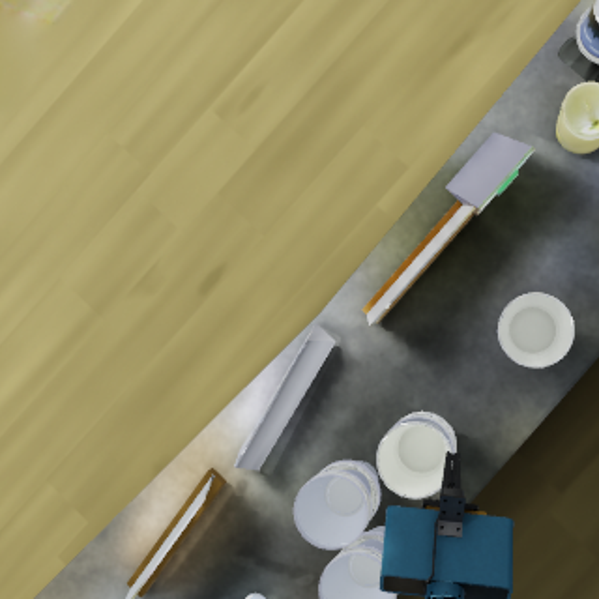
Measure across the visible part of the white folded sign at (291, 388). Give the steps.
Physical span ≈ 22.7 cm
Edges: (245, 467), (325, 332)
Span in pixels = √((325 − 245)² + (467 − 332)²) = 157 px
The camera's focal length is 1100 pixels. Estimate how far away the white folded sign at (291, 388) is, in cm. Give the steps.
Distance = focal length × physical span / span in pixels = 1100 × 22.7 / 157 = 159.0 cm
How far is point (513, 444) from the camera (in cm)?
159.0
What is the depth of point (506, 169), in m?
1.472
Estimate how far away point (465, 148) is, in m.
1.611
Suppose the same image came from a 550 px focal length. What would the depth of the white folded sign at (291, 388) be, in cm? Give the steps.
Distance = focal length × physical span / span in pixels = 550 × 22.7 / 157 = 79.5 cm
